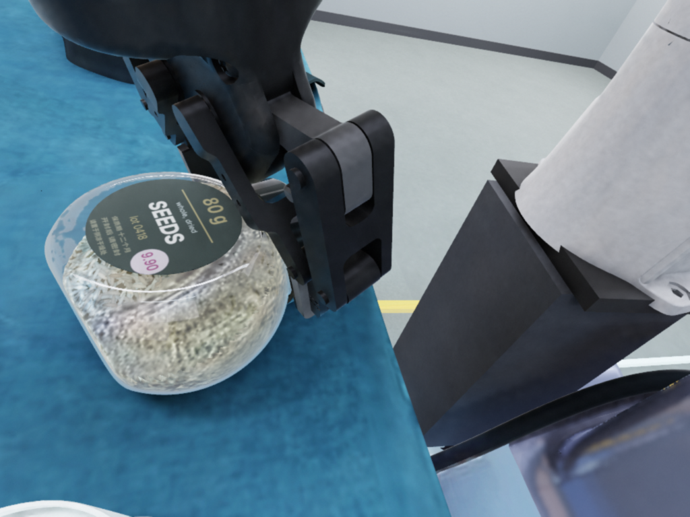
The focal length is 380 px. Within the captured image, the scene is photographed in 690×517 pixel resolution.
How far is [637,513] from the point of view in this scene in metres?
0.245

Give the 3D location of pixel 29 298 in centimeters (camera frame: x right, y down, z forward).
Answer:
(-15.3, 1.9, 18.3)

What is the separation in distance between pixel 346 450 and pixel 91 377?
0.115m

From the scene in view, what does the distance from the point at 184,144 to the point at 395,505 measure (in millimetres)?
188

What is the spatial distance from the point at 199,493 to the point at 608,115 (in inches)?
12.56

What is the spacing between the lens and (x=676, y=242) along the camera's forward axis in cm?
24.3

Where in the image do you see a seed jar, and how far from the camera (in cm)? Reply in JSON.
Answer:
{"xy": [126, 250], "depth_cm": 13.0}

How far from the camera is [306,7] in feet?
0.289

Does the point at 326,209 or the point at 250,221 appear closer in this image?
the point at 326,209

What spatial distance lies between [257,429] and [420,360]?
0.357 m

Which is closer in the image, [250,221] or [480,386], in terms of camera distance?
[250,221]

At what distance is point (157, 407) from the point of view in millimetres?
160

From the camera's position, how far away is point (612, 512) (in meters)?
0.261

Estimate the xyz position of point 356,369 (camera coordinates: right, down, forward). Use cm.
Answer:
(0.6, 5.7, 19.2)

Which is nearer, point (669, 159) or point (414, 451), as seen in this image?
point (414, 451)

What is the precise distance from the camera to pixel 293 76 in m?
0.095

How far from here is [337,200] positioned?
0.088 m

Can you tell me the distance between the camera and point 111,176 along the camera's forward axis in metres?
0.255
